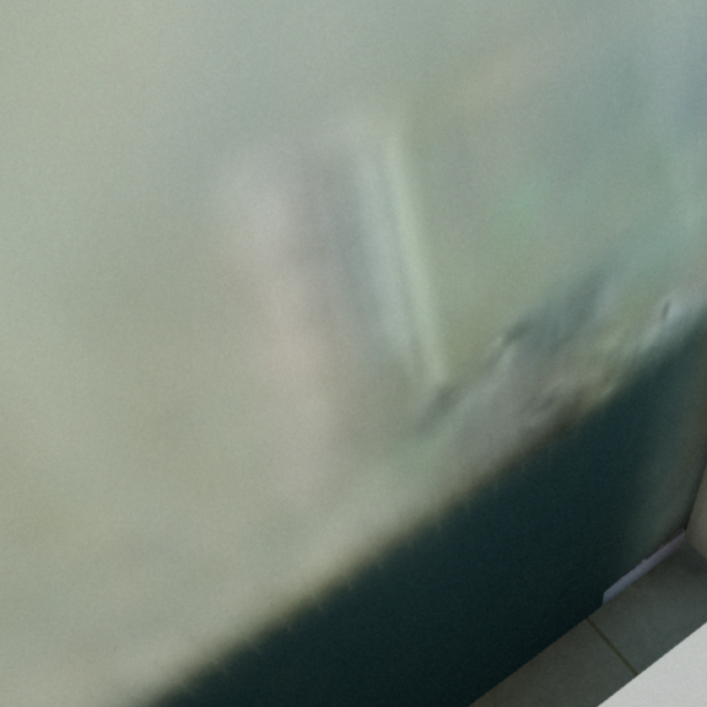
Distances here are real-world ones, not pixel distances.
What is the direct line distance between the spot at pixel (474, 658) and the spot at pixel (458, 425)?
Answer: About 29.6 inches
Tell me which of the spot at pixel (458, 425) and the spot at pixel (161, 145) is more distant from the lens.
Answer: The spot at pixel (458, 425)
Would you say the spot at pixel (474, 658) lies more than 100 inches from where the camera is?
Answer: No
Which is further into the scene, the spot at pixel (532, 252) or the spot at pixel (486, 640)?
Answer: The spot at pixel (486, 640)
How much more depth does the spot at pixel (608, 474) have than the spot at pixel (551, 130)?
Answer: About 22.6 inches
